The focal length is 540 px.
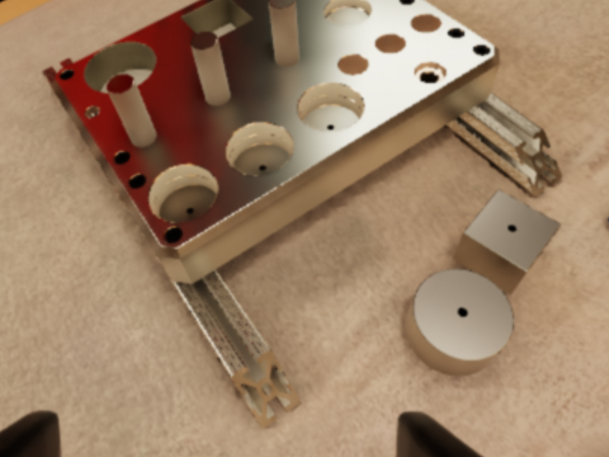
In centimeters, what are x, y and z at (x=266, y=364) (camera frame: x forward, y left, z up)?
(28.9, 2.2, -7.2)

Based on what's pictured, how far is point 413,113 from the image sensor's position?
324mm

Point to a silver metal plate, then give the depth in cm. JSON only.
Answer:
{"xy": [288, 134], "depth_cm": 31.8}

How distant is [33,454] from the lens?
9.7 cm

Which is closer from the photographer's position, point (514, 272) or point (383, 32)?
point (514, 272)

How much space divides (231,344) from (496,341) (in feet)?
0.446

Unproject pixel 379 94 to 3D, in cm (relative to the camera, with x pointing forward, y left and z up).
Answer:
(32.9, -4.4, 8.2)

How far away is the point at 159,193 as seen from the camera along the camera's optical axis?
0.311 m

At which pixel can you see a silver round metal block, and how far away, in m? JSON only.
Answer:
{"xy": [481, 328], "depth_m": 0.288}

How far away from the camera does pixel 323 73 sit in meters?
0.341

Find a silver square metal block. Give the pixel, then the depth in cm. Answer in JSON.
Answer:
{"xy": [504, 257], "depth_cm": 30.5}

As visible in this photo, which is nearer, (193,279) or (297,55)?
(193,279)

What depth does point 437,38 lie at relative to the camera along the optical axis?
352 mm

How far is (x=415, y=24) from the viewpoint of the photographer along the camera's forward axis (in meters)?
0.371

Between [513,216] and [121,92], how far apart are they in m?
0.229

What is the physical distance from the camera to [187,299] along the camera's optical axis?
0.305 meters

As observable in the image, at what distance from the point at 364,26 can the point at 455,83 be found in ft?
0.251

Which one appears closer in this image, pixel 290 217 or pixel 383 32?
pixel 290 217

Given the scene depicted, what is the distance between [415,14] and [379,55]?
0.046 metres

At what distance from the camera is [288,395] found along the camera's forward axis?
296 mm
